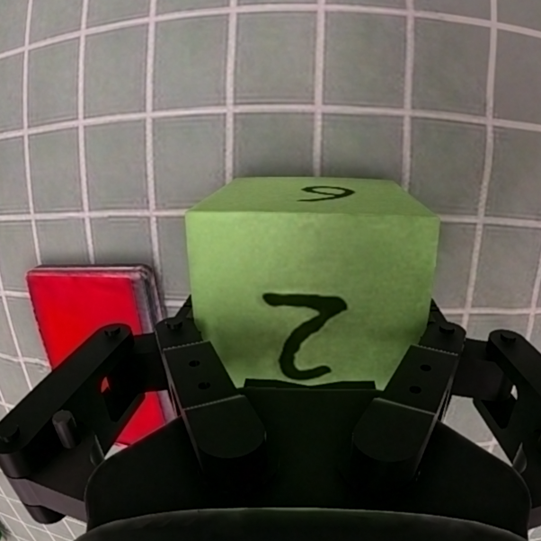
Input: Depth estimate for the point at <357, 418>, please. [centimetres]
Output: The point at <357, 418> is at a depth of 7.7 centimetres.
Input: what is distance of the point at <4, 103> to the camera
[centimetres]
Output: The point at <4, 103> is at a depth of 17.7 centimetres.
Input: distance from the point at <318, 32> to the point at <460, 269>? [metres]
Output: The direct distance between the point at <318, 32> and the point at <460, 269> works out to 0.130 metres.
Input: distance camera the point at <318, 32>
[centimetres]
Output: The point at <318, 32> sits 15.2 centimetres from the camera.
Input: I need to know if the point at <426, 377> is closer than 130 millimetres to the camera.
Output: yep
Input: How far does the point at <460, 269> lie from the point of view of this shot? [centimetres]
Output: Seen from the camera, the point at <460, 269> lies at a depth of 17.9 centimetres.
